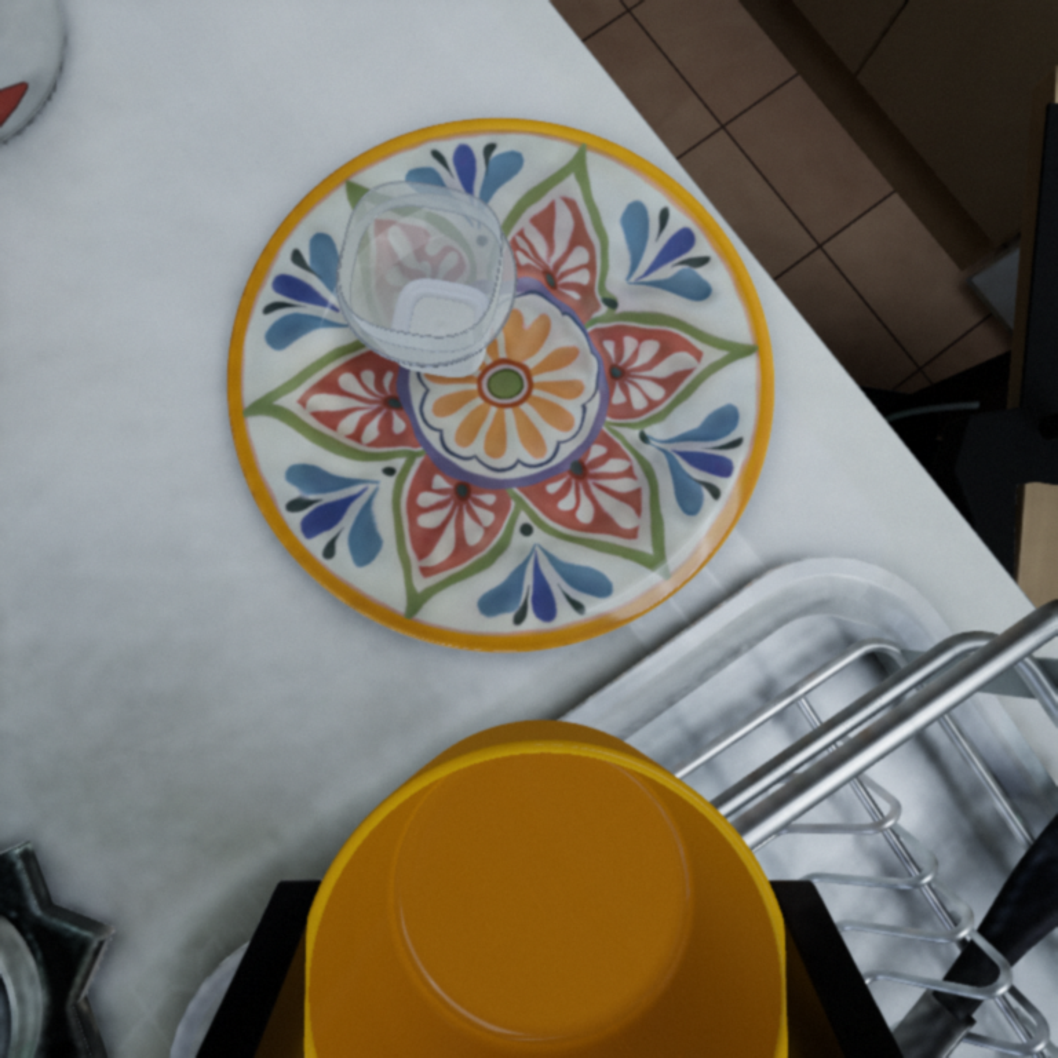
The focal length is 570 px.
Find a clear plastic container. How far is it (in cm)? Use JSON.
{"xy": [394, 294], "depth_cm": 28.2}
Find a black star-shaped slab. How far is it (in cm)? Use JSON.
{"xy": [25, 893], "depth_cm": 25.6}
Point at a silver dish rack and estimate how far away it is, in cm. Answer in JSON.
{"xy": [934, 697], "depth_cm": 15.4}
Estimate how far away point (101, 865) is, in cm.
26.7
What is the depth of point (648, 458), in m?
0.285
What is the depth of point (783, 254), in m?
1.264
